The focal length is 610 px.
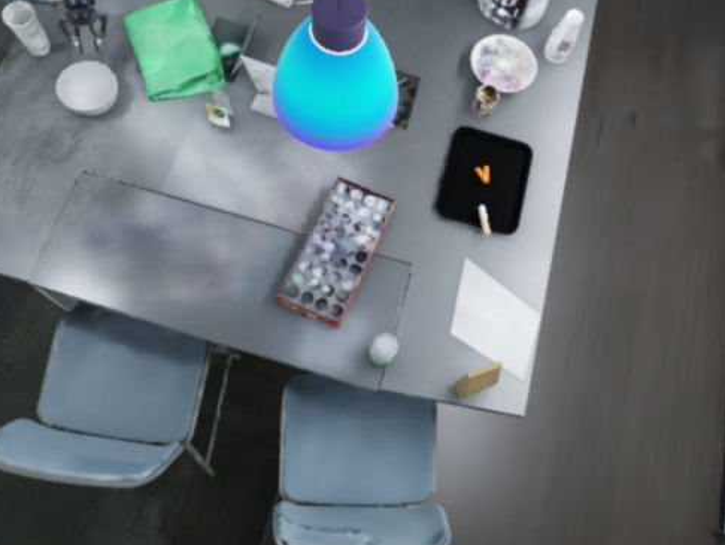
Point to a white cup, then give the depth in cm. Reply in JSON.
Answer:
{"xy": [33, 41], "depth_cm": 185.2}

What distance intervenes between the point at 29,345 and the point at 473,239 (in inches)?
76.34

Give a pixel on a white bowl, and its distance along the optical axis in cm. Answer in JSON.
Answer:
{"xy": [82, 79], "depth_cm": 188.5}

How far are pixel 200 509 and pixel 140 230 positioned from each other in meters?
1.255

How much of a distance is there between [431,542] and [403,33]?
1.581 metres

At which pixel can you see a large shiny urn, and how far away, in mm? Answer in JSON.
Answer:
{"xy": [524, 6], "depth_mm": 2019}

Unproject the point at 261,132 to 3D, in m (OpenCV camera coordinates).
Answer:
(-0.310, -0.433, 1.891)

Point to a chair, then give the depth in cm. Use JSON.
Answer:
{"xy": [135, 388], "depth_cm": 197.4}

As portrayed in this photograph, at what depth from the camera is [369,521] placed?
1759 millimetres

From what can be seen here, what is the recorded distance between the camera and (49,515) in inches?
94.00

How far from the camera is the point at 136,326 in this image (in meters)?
2.034

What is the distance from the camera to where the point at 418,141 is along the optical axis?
75.62 inches

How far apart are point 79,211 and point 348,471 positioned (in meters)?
1.124

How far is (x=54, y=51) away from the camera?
76.03 inches

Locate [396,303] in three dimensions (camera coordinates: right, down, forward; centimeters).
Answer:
(9.6, 9.0, 174.3)

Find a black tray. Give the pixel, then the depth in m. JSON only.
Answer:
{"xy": [485, 187], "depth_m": 1.880}

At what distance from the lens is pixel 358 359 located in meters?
1.684

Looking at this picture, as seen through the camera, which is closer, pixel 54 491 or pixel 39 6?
pixel 39 6

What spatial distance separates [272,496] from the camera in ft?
8.086

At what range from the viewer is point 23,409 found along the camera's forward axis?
2506mm

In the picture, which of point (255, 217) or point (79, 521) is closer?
point (255, 217)

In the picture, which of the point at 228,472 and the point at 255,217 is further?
the point at 228,472
